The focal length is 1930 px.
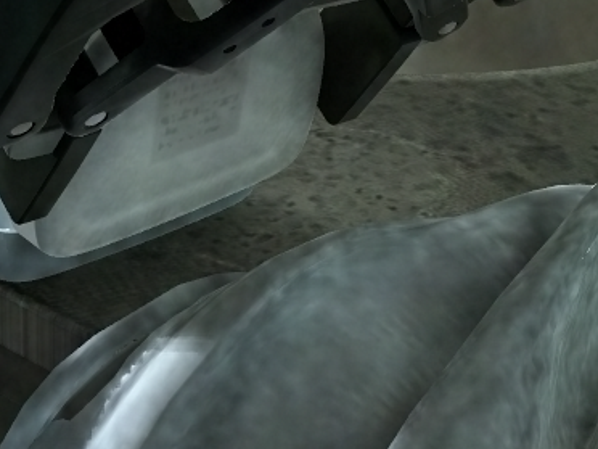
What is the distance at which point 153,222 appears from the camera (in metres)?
0.431

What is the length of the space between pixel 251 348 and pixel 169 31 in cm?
7.7

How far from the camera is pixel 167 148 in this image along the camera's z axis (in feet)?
1.369

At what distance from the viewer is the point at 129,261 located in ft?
1.496

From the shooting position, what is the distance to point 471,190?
498mm

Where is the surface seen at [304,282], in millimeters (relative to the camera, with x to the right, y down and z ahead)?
(1, 12, 402)

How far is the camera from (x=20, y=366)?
1.476 feet

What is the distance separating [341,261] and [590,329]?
0.054 metres

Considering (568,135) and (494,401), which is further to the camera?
(568,135)

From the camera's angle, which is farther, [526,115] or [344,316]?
[526,115]

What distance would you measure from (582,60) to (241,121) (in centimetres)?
44.0

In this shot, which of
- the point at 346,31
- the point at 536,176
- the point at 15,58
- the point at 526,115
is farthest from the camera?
the point at 526,115

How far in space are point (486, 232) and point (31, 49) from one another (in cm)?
13.5

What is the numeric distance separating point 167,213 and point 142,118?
0.033 meters

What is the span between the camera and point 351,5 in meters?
0.429

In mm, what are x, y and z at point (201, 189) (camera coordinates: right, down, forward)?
(-22, -8, 435)

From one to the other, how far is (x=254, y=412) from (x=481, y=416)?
0.055 metres

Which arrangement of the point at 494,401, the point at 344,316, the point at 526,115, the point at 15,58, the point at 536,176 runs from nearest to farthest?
the point at 15,58 < the point at 494,401 < the point at 344,316 < the point at 536,176 < the point at 526,115

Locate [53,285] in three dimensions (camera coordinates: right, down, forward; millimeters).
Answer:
(-56, 14, 444)

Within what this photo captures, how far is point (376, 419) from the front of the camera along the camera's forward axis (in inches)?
15.41

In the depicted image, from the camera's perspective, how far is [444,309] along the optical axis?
0.411 m

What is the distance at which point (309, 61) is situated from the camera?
433 millimetres
